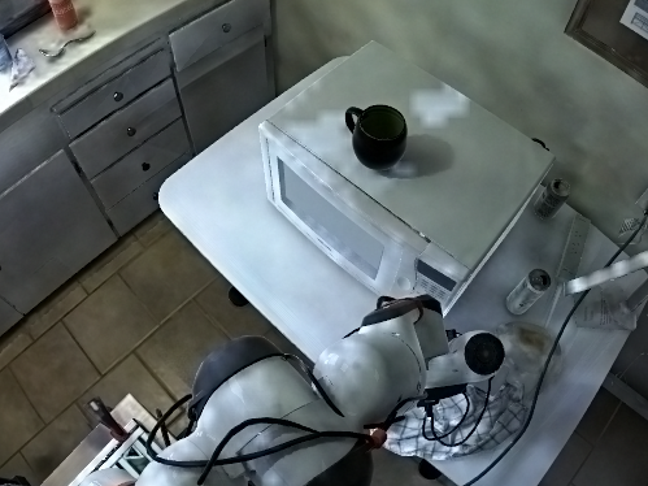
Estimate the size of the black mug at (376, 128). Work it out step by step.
True span ≈ 12.3 cm
Endpoints: (376, 105), (376, 169)
Apparent span = 169 − 105 = 64 px
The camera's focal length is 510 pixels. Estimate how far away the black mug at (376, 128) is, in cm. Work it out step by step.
Distance from the camera = focal length × true span ÷ apparent span = 510 × 12.3 ÷ 64 = 98.0 cm
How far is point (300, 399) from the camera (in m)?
0.466
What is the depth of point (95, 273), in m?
1.914
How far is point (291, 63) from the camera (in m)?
1.918
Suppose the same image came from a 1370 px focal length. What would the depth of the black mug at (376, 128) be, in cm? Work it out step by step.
Distance from the camera = focal length × true span ÷ apparent span = 1370 × 12.3 ÷ 64 = 263.3 cm
